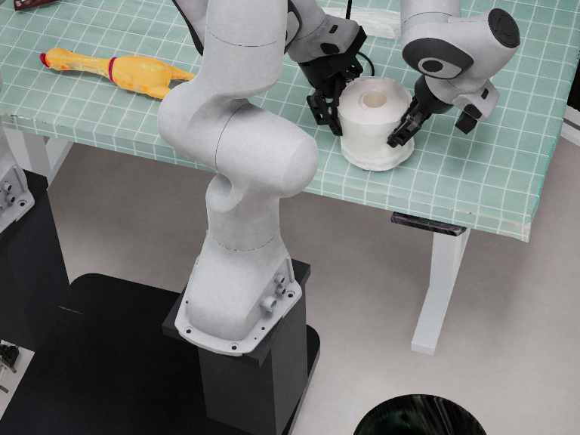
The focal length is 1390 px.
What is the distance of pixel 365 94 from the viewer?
95.19 inches

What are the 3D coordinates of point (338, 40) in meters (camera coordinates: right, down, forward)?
(0.080, -0.292, 2.300)

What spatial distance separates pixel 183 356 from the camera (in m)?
2.87

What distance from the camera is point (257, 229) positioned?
2.10 metres

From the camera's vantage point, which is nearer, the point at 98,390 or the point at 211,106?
the point at 211,106

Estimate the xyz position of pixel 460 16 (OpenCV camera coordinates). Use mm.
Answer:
(267, -314, 2182)

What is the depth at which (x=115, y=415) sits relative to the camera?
2.78 m

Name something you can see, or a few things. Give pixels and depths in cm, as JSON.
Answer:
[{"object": "rubber chicken", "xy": [136, 72], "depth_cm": 254.0}]

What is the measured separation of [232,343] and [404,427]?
0.63 meters

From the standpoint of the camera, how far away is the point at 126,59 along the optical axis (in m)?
2.55

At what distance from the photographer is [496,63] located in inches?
85.51

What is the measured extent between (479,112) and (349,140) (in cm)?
25.9

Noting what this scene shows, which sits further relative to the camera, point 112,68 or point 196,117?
point 112,68

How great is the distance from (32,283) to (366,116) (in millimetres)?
685

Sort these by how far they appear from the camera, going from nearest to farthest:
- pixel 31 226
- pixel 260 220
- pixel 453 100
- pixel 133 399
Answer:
pixel 260 220
pixel 453 100
pixel 31 226
pixel 133 399

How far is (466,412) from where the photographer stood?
2604 mm

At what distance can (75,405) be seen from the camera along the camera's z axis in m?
2.80

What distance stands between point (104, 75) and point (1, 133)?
1.101ft
